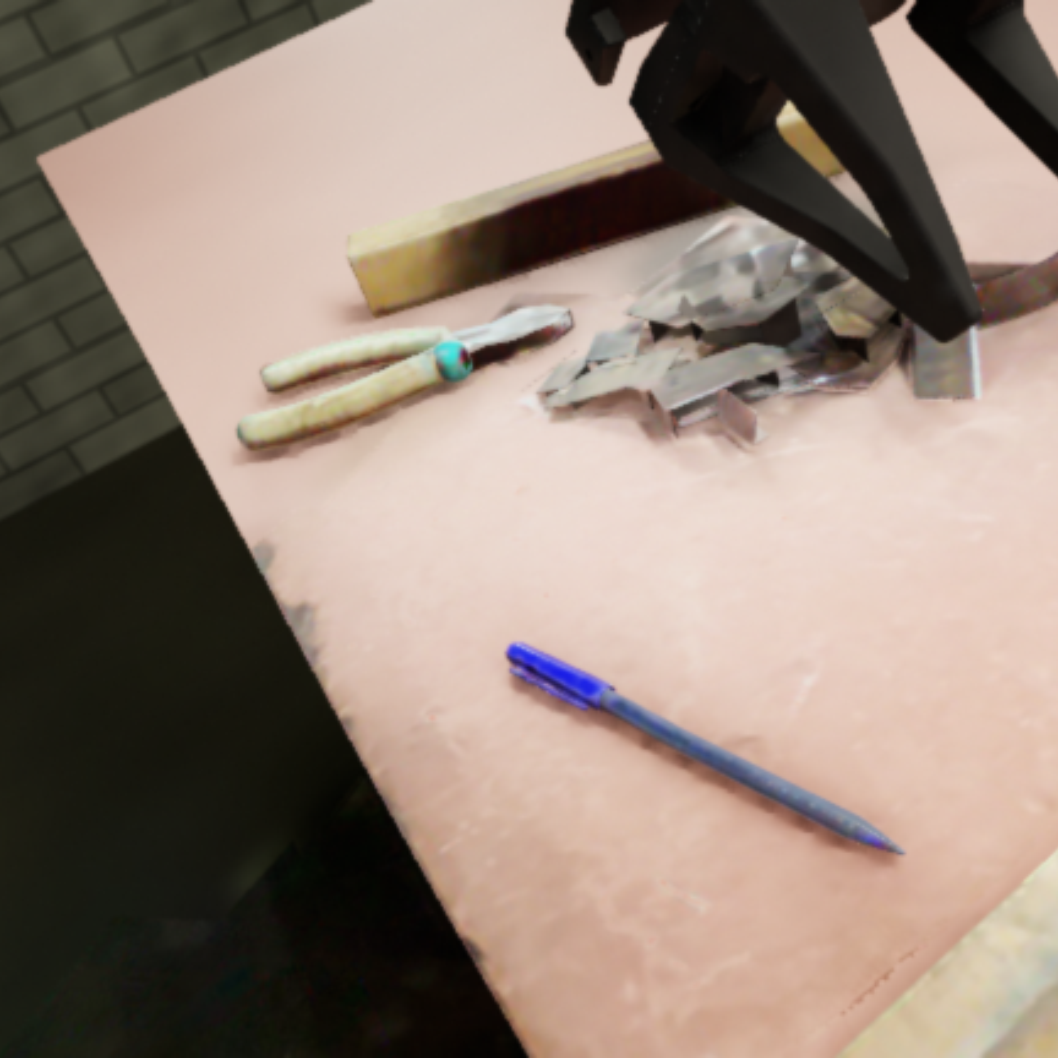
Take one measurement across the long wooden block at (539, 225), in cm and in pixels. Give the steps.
True size ≈ 4.4 cm
Opposite edges: (525, 179), (552, 264)
Apparent size = √((552 − 525)² + (264 − 179)²) = 89 px
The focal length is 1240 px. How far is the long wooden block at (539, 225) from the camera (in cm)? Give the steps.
Depth = focal length × true size ÷ apparent size = 1240 × 4.4 ÷ 89 = 61.3 cm
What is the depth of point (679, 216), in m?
0.63
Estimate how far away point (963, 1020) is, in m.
0.29
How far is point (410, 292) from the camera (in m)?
0.64
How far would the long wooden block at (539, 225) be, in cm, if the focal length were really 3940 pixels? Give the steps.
Depth = focal length × true size ÷ apparent size = 3940 × 4.4 ÷ 89 = 194.8 cm
